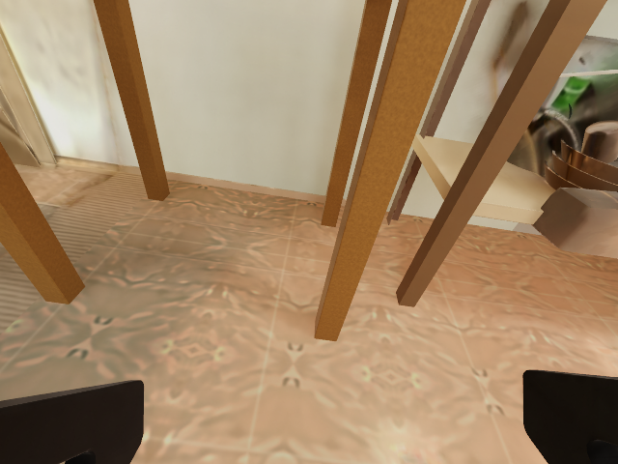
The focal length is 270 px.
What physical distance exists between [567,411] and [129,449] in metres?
0.09

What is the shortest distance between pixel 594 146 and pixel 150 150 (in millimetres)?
938

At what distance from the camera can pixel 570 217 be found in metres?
0.43

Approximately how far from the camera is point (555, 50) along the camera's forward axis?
318 mm

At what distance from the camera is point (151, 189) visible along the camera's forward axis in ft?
2.58

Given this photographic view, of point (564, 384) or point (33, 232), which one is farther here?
point (33, 232)

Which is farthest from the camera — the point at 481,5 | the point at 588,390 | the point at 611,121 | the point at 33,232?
the point at 481,5

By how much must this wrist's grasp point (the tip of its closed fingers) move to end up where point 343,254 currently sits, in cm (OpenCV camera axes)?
(4.4, -0.8, 32.6)

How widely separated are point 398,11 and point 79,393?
32.1cm

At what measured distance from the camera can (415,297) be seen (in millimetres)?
607

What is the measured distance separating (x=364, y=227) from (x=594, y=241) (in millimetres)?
379

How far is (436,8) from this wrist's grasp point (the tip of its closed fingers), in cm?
28.4

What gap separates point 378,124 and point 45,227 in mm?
541

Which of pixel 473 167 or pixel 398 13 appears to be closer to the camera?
pixel 398 13

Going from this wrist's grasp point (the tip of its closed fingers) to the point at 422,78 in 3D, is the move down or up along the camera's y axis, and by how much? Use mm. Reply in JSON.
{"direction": "up", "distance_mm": 180}

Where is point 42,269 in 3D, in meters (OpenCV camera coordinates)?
(-0.447, 0.062, 0.459)

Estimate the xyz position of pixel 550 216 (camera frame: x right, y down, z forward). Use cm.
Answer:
(40.8, -2.7, 46.0)

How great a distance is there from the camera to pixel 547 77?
335mm

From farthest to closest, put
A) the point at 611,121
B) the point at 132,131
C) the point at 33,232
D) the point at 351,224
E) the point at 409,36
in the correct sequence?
the point at 132,131, the point at 611,121, the point at 33,232, the point at 351,224, the point at 409,36

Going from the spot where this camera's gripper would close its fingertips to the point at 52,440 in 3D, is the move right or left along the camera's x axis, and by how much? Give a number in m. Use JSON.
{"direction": "left", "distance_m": 0.045}

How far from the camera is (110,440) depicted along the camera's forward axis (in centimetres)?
5.4

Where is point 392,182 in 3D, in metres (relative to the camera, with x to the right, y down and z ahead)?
(0.096, -0.057, 0.314)

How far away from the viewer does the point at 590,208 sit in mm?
401

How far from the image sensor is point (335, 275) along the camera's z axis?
419 millimetres

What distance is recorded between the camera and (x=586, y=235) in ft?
1.38

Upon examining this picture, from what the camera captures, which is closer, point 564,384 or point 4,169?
point 564,384

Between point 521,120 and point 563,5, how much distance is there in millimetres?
120
